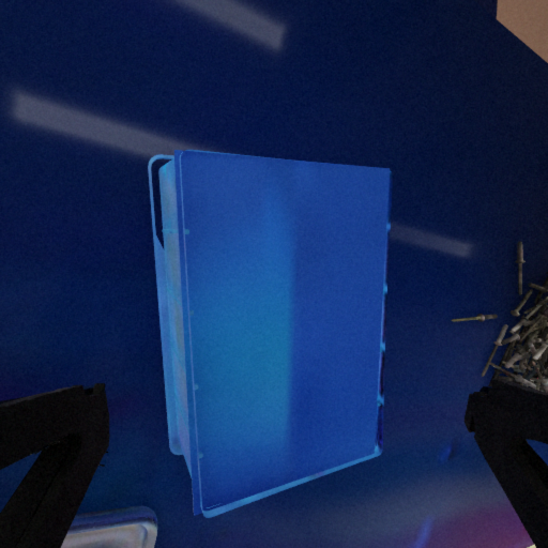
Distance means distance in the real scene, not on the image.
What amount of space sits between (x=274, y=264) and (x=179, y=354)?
5.7 centimetres

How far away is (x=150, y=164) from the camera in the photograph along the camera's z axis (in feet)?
0.416

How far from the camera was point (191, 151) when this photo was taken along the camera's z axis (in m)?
0.092

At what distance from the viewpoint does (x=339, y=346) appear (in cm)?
12.4

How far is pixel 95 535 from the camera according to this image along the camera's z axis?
5.53 inches

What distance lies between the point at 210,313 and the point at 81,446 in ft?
0.162

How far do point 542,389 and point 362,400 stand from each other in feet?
0.804

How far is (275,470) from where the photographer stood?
0.398 ft

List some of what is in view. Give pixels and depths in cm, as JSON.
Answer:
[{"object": "empty blue plastic bin", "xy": [285, 323], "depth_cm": 11.3}]

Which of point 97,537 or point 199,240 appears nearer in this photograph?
point 199,240

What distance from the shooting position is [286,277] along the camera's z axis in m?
0.110

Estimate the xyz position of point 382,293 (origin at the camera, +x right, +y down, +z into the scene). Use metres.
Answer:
(0.048, 0.009, 0.128)

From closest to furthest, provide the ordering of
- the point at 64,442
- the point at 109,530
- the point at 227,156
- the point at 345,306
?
1. the point at 64,442
2. the point at 227,156
3. the point at 345,306
4. the point at 109,530

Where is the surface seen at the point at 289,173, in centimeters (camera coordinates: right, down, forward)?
(0.6, -3.6, 10.5)

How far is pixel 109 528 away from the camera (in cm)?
13.9

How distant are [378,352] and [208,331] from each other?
0.078m

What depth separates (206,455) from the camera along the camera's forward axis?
109mm
